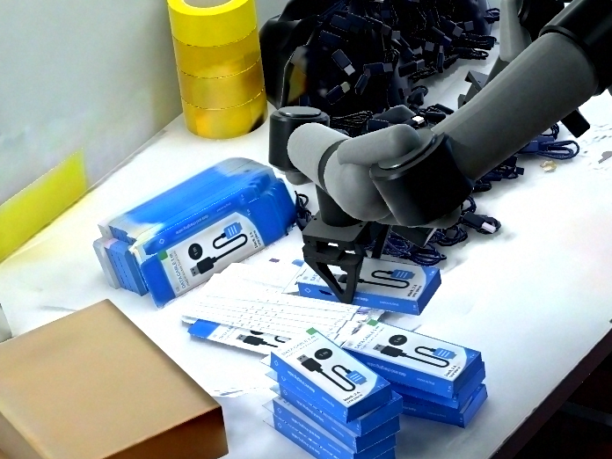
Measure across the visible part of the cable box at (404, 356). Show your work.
Actual size ~ 16.0 cm
Opposite edges: (347, 339), (472, 377)
Size in pixels = sqrt((472 - 347)**2 + (377 - 339)**2) = 131 px
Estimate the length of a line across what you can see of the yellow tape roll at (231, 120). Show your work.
Actual size ~ 11.7 cm
Opposite edges: (184, 120), (268, 109)
Size in pixels = sqrt((268 - 184)**2 + (120 - 109)**2) = 85 px
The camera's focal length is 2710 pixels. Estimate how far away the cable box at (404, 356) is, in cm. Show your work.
Distance = focal length * actual size / size in pixels = 2710 * 16.0 / 131 = 331.0 cm
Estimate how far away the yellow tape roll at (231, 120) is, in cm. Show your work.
Distance = focal length * actual size / size in pixels = 2710 * 11.7 / 85 = 373.0 cm
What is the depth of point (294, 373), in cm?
309.7
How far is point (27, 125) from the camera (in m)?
3.545
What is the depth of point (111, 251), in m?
3.458
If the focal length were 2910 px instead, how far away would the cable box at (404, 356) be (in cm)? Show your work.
Distance = focal length * actual size / size in pixels = 2910 * 16.0 / 131 = 355.4 cm
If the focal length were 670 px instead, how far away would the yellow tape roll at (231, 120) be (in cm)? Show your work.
Distance = focal length * actual size / size in pixels = 670 * 11.7 / 85 = 92.2 cm
